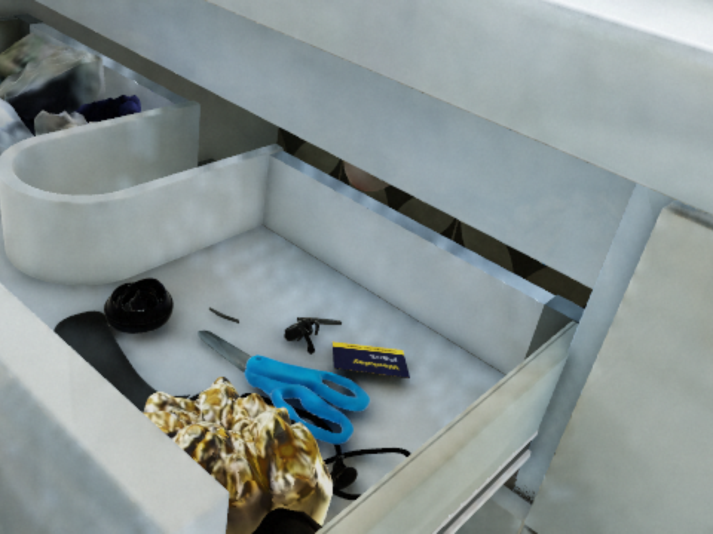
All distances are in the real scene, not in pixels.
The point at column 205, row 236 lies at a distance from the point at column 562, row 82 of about 32.1 centimeters.
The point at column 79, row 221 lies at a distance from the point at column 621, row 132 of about 35.0 centimeters.
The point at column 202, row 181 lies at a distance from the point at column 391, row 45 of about 19.8 centimeters.
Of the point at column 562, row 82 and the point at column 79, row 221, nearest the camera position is the point at column 562, row 82.
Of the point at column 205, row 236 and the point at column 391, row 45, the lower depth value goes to the point at column 391, row 45.
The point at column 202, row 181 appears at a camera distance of 56.8 centimeters.
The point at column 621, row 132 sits 36.9 centimeters from the camera.
